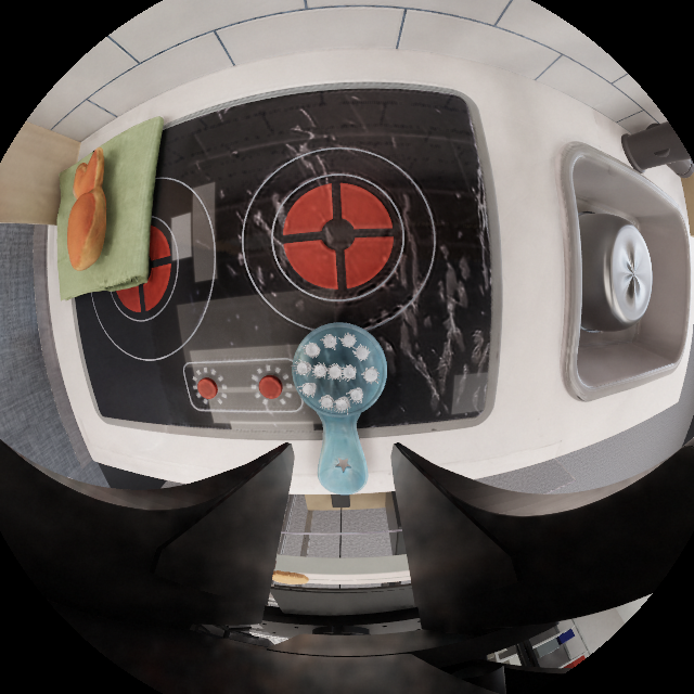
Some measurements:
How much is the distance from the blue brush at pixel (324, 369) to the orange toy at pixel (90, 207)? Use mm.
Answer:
~159 millimeters.
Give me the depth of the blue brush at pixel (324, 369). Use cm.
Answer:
~10.3 centimeters.
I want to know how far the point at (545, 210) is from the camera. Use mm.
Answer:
~112 millimeters.
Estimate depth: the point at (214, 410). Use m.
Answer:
~0.136 meters.
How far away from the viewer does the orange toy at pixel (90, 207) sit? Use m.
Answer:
~0.086 meters.
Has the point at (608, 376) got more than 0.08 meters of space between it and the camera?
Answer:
Yes.
